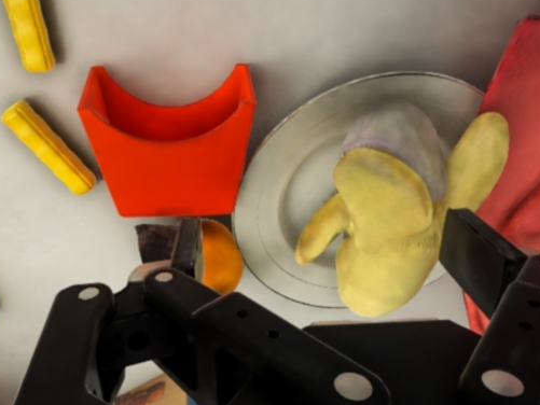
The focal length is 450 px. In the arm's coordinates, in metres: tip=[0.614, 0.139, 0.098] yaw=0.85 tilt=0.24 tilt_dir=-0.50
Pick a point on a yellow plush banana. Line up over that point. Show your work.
Yellow plush banana: pixel (387, 256)
Where the gripper would land: (288, 146)
Offset right in the image: about 0.042 m
Offset up in the image: about -0.040 m
Image right, in the arm's axes = (cos(yaw), sin(yaw)) = (cos(0.85), sin(0.85)) = (0.660, 0.751)
Image up, in the arm's axes = (-sin(yaw), cos(yaw)) = (-0.751, 0.660)
Move = offset right * image right + offset up * image up = 0.042 * (0.660, 0.751) + (-0.040) * (-0.751, 0.660) = (0.058, 0.005) m
New position = tip + move = (0.614, 0.139) + (0.058, 0.005) = (0.672, 0.144) m
Length of the move = sqrt(0.058^2 + 0.005^2) = 0.058 m
Lined up before moving (within 0.02 m)? 0.058 >= 0.02, so no
